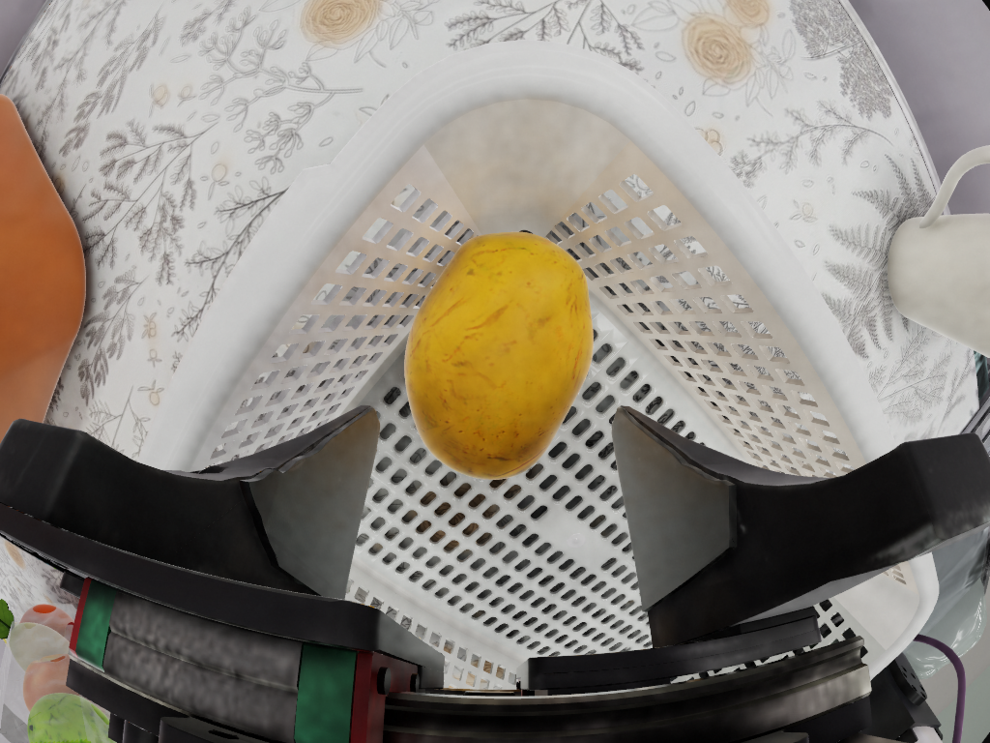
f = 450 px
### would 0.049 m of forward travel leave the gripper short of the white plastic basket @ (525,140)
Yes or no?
no

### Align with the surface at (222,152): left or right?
left

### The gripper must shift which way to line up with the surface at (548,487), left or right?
right

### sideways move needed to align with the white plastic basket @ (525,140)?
right 0.007 m

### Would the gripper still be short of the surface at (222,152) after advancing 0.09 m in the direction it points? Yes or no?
yes

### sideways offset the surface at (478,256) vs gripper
left 0.006 m

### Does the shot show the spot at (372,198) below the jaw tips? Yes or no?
no

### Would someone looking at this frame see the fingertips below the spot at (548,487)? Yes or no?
no

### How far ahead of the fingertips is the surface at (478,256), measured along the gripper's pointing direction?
0.033 m

